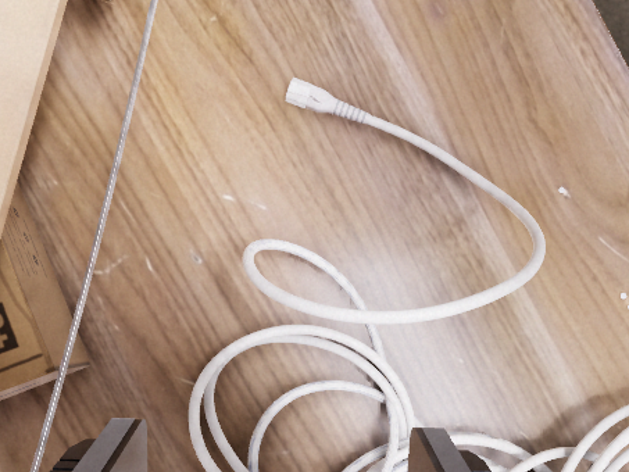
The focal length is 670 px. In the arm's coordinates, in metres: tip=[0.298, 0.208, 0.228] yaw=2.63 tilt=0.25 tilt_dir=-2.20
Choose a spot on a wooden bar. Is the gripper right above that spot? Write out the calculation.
Wooden bar: pixel (21, 59)
Spot straight below the gripper: (271, 395)
Error right in the picture ≈ -0.106 m
Error up in the picture ≈ 0.139 m
Picture right, in the arm's axes = (cos(yaw), sin(yaw)) = (cos(2.63), sin(2.63)) = (-0.872, 0.490)
Picture up, in the arm's axes = (-sin(yaw), cos(yaw)) = (-0.490, -0.872)
Move = error right × picture right + error up × picture up = -0.106 × (-0.872, 0.490) + 0.139 × (-0.490, -0.872) = (0.024, -0.173) m
New position = tip + move = (0.298, 0.208) + (0.024, -0.173) = (0.322, 0.035) m
Distance to move = √(0.024² + (-0.173)²) = 0.175 m
Lined up (within 0.02 m)? 0.175 ≥ 0.02, so no
